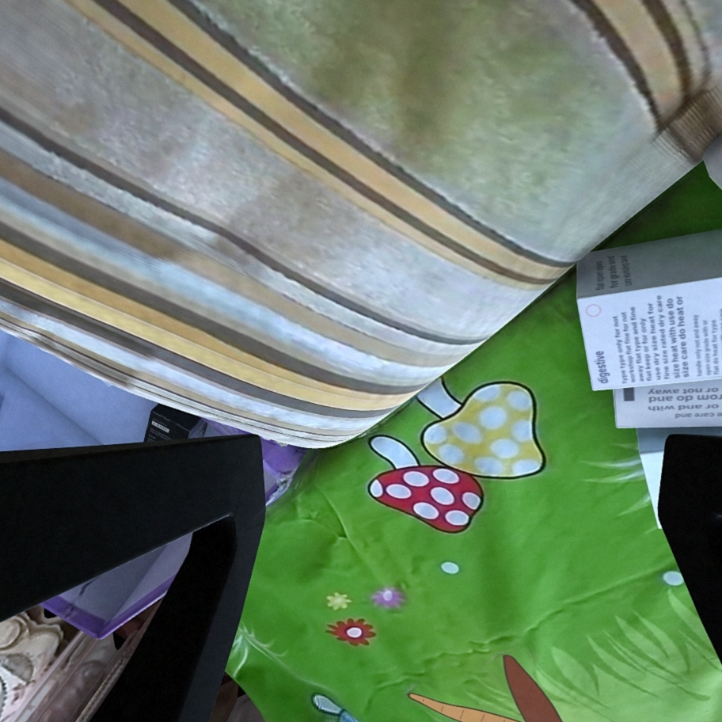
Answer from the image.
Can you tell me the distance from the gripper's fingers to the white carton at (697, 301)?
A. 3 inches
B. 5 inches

B

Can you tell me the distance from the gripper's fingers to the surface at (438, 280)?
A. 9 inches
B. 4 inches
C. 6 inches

B

